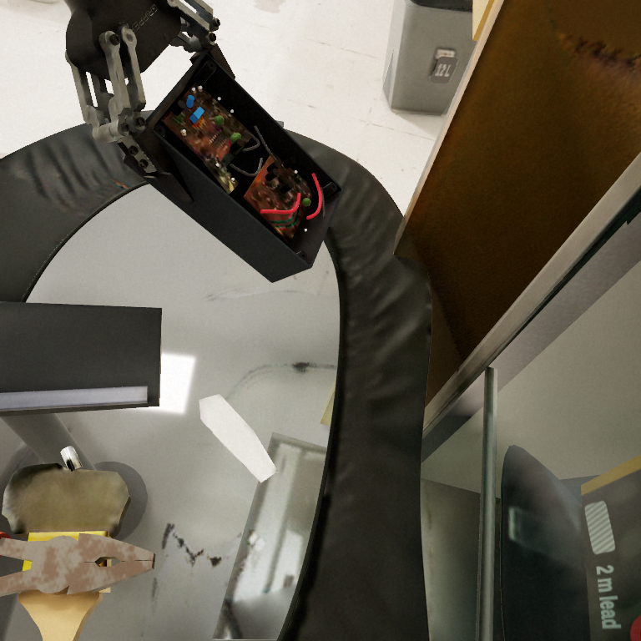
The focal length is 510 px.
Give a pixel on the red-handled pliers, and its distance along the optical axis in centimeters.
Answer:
(78, 569), 29.7 centimeters

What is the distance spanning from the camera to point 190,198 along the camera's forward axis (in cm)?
35.5

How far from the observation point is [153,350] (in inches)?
15.68

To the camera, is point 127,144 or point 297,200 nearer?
point 127,144

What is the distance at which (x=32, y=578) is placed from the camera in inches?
11.54

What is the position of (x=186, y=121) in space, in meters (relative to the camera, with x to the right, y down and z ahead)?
(-0.095, -0.141, 0.362)

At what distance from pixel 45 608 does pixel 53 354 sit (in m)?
0.17

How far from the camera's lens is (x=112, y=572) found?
298mm

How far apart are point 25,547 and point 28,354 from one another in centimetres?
14.0

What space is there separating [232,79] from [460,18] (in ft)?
3.36

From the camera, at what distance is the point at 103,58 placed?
11.32 inches

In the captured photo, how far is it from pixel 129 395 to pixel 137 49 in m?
0.23

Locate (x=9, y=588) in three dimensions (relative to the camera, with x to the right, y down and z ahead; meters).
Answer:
(-0.176, 0.152, 0.290)

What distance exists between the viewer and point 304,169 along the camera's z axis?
42.4cm

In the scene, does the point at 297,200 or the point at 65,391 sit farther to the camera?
the point at 297,200

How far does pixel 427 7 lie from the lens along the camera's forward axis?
1146mm

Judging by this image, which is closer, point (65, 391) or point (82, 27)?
point (82, 27)

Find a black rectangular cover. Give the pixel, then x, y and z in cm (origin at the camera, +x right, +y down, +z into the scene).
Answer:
[66,340], at (-19.4, 1.6, 39.1)

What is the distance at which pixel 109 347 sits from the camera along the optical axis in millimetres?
393
